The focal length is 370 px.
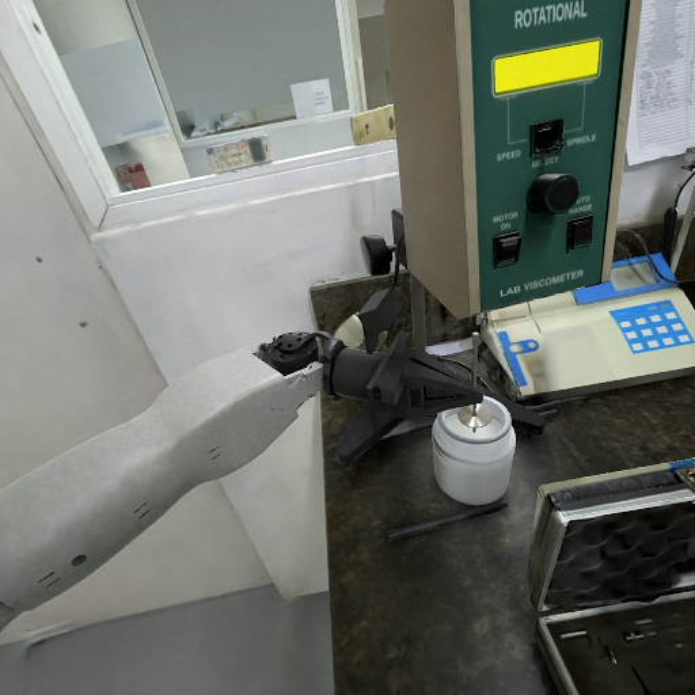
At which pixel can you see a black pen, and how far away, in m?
(420, 528), 0.410 m

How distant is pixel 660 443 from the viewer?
460mm

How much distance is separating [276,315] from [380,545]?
1.339 feet

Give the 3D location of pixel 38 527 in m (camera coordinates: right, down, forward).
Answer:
(-0.239, 0.139, 0.287)

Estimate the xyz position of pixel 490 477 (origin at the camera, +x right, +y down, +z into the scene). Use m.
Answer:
(0.153, 0.138, 0.396)

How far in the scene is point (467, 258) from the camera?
0.225 metres

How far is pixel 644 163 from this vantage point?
23.03 inches

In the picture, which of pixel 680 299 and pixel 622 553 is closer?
pixel 622 553

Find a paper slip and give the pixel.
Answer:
[468, 342]

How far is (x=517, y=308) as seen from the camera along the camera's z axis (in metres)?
0.581

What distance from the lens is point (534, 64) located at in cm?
19.3

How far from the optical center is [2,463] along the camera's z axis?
2.699ft

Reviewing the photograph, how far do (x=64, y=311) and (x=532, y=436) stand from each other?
790 millimetres

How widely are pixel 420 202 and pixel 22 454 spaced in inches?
39.38

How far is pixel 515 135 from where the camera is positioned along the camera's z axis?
0.672ft

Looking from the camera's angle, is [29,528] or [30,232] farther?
[30,232]

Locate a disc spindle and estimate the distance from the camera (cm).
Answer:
(481, 416), 38.4 cm

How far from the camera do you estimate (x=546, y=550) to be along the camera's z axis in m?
0.263

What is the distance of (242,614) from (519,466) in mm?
1176

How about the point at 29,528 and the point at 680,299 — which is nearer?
the point at 29,528
